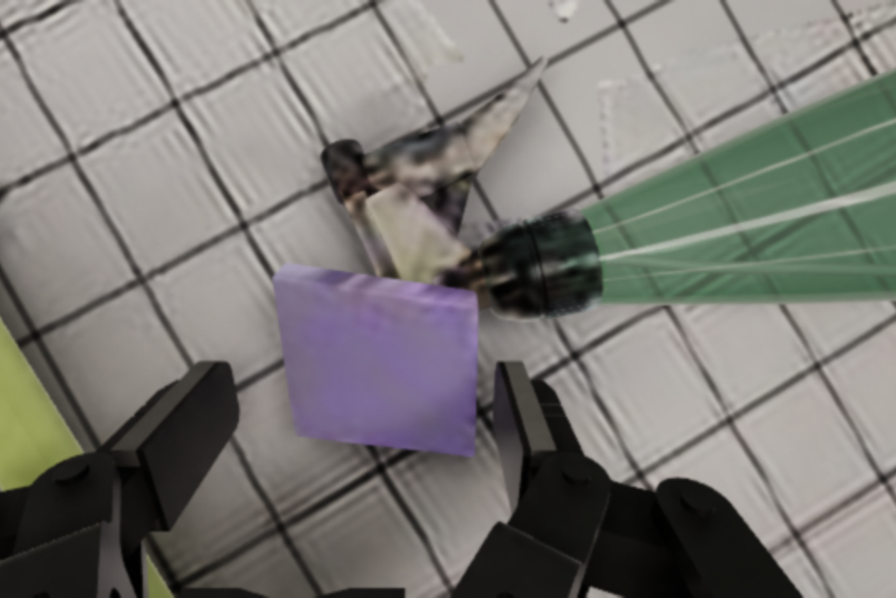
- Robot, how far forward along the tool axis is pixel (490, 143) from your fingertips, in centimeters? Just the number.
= 4.1
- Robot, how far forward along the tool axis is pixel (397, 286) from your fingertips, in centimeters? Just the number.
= 0.6
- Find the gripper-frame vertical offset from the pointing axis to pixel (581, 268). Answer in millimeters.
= 33 up
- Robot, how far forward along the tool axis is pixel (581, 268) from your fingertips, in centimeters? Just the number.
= 0.8
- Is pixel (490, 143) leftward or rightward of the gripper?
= right
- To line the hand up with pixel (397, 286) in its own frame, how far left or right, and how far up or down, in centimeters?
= 0.9 to the right, then 2.8 up
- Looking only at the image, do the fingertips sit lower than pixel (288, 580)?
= no
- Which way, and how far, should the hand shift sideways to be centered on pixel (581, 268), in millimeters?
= 60 to the right
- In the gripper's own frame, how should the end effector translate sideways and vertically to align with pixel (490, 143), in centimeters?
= 3.8 to the right, then 6.4 up
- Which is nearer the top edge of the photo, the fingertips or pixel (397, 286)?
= pixel (397, 286)
